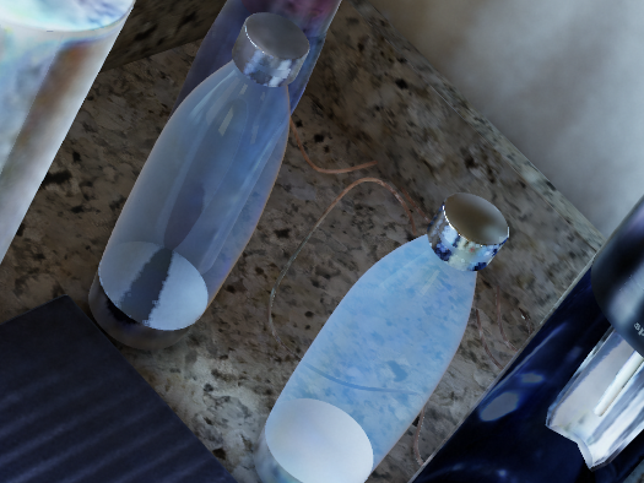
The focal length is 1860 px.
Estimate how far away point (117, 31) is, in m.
1.06
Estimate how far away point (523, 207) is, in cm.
148.2
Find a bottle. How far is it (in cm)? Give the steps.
Position in the image: (394, 302)
Opposite edges: (331, 315), (437, 386)
Apparent size = √((437 - 331)² + (386 - 315)²) = 128 px
Actual size ≈ 8.2 cm
Distance from the camera = focal length × actual size / apparent size = 1860 × 8.2 / 128 = 119.2 cm
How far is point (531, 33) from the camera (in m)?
1.44
